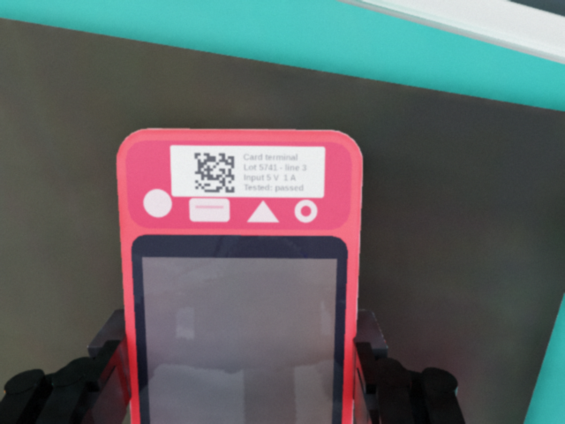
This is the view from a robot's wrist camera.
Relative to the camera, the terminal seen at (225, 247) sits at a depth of 99 mm.
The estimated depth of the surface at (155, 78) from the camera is 149 mm.
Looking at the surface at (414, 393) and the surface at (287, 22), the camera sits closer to the surface at (414, 393).
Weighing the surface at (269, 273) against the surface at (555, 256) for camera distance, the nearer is the surface at (269, 273).
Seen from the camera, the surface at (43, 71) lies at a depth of 149 mm.
